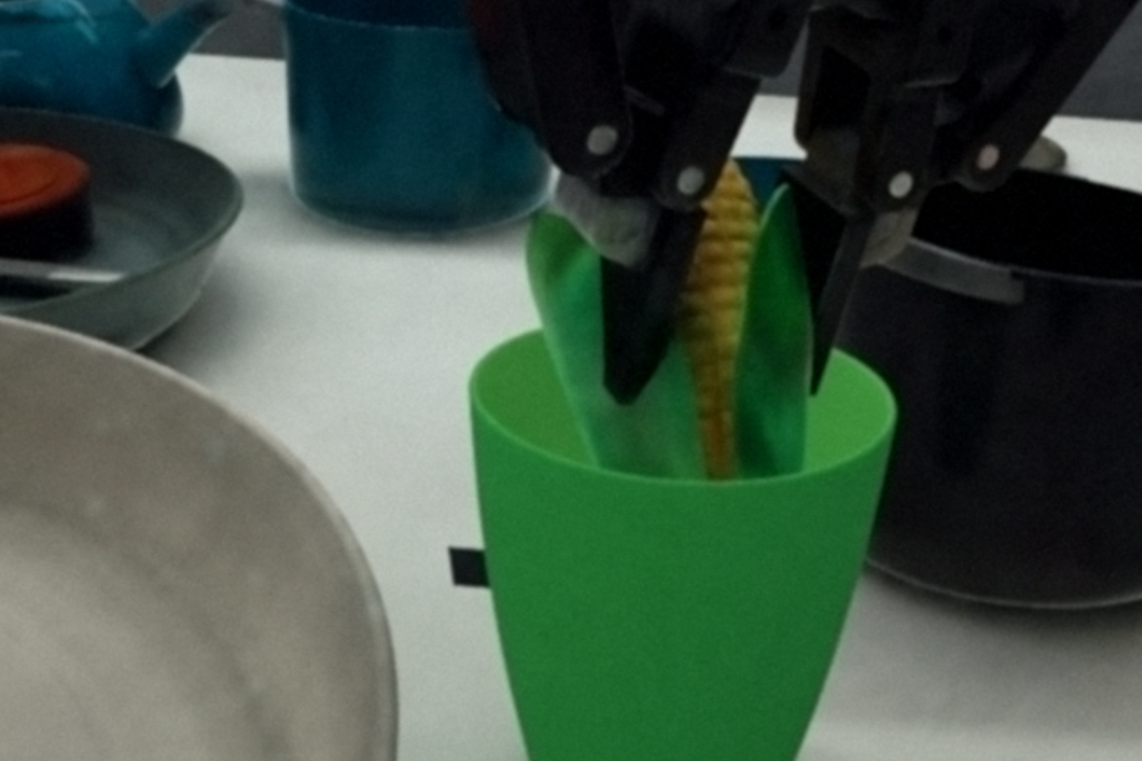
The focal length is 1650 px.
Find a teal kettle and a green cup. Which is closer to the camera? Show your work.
Teal kettle: pixel (35, 65), depth ≈ 65.9 cm
Green cup: pixel (687, 675), depth ≈ 27.7 cm
Compare the depths: 27.7 < 65.9
Closer to the camera: green cup
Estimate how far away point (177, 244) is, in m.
0.578
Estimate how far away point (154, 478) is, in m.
0.290
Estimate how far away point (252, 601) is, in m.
0.268
